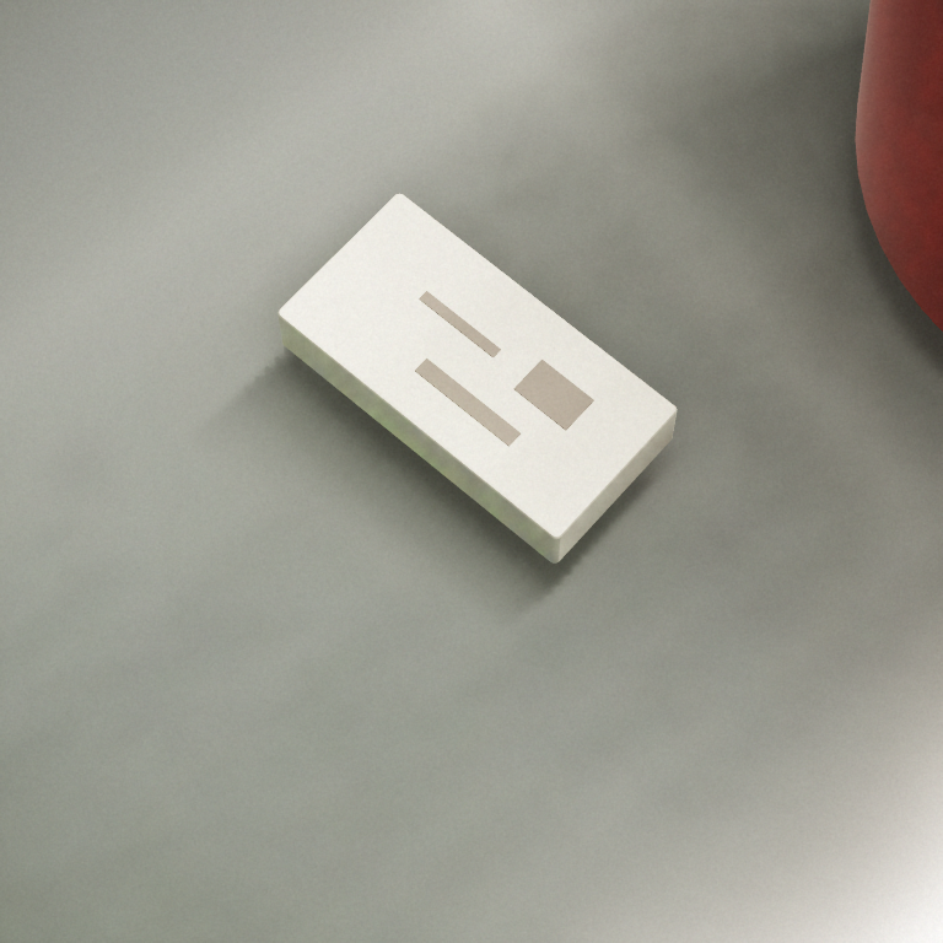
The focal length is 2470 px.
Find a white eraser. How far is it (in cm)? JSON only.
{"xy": [373, 311], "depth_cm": 39.9}
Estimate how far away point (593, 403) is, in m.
0.39
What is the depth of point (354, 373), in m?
0.40
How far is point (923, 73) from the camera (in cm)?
35.8
